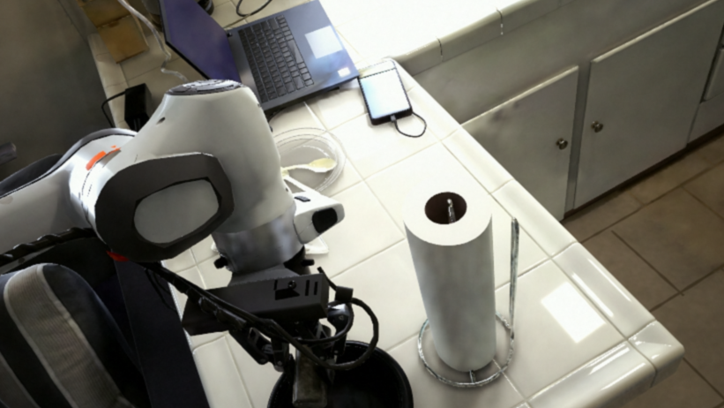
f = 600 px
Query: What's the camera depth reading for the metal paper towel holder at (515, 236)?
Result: 2.1 ft
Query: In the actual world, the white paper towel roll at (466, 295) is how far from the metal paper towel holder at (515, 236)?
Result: 0.3 ft
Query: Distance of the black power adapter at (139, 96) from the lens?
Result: 4.2 ft
